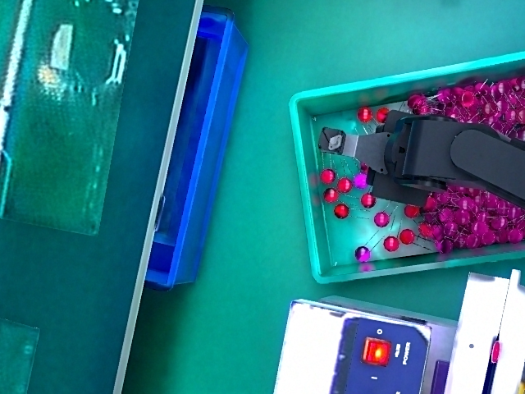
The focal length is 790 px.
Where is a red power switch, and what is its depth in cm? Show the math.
Location: (376, 356)
Edges: (375, 362), (379, 342)
Span in pixels = sqrt((379 - 375)^2 + (362 - 342)^2) = 20 px
Actual span ≈ 1.8 cm
Depth = focal length * actual span / span in pixels = 790 * 1.8 / 20 = 71.1 cm
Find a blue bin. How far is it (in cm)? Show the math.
Location: (190, 242)
Edges: (169, 290), (229, 9)
Span in pixels = sqrt((229 - 169)^2 + (290 - 9)^2) = 287 px
Actual span ≈ 34.2 cm
Depth = focal length * actual span / span in pixels = 790 * 34.2 / 287 = 94.1 cm
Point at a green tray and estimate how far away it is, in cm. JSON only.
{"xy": [328, 259], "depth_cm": 100.0}
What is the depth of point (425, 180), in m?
0.803
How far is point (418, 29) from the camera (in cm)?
101.9
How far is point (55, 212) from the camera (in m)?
0.769
